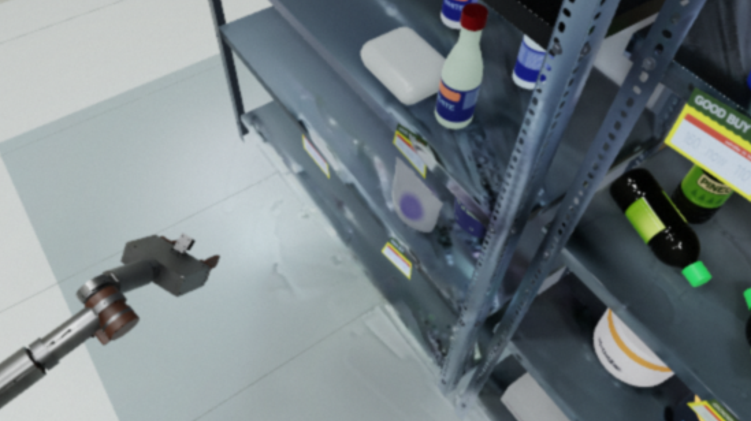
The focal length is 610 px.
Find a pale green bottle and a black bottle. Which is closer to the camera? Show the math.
Pale green bottle: pixel (452, 90), depth ≈ 100.6 cm
Black bottle: pixel (681, 245), depth ≈ 87.1 cm
Depths: 87.1 < 100.6
Answer: black bottle
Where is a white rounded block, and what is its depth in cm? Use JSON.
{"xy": [397, 71], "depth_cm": 109.1}
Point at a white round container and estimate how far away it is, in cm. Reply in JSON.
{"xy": [624, 357], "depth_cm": 113.5}
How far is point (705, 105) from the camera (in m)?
0.604
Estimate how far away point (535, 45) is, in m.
1.058
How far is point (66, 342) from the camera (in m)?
0.965
